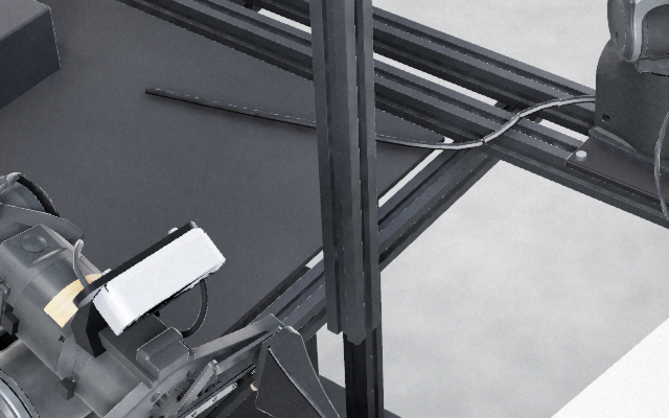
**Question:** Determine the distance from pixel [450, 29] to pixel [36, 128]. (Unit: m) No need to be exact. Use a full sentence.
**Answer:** distance from pixel [450, 29] to pixel [36, 128] is roughly 1.5m

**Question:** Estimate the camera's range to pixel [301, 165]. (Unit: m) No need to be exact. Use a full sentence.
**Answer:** Pixel [301, 165] has a depth from the camera of 1.4m.

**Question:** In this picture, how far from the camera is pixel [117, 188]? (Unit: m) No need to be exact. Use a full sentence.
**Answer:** Pixel [117, 188] sits 1.4m from the camera.

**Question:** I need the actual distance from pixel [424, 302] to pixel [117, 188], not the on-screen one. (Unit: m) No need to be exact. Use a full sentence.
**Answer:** The distance of pixel [424, 302] from pixel [117, 188] is about 1.0m.

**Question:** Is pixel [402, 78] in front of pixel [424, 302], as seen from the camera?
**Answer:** yes

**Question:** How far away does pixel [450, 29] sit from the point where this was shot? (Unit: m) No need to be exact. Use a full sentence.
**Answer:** The range from the camera to pixel [450, 29] is 2.8m.

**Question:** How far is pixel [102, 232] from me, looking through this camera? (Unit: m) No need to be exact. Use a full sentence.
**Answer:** The distance between the lens and pixel [102, 232] is 1.3m.

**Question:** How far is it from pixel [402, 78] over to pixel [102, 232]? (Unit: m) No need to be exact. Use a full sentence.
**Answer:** In the real scene, pixel [402, 78] and pixel [102, 232] are separated by 0.3m, point to point.

